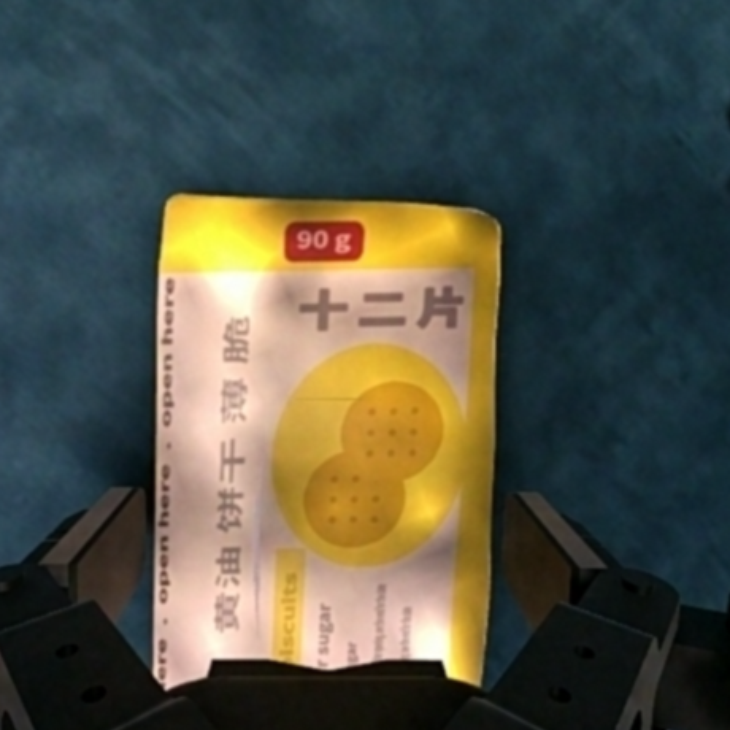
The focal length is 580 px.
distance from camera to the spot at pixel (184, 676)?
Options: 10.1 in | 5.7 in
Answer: 5.7 in
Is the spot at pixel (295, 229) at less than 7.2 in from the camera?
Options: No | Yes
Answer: Yes
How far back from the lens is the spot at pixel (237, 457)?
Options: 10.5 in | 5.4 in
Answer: 5.4 in
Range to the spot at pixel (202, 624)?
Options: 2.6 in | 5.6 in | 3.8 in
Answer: 5.6 in
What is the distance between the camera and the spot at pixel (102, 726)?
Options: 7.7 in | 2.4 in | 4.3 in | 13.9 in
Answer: 2.4 in
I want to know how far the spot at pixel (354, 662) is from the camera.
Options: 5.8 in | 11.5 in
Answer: 5.8 in
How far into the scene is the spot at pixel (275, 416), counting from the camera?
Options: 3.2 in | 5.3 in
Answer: 5.3 in
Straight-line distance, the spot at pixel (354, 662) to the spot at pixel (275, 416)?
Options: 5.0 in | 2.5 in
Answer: 2.5 in
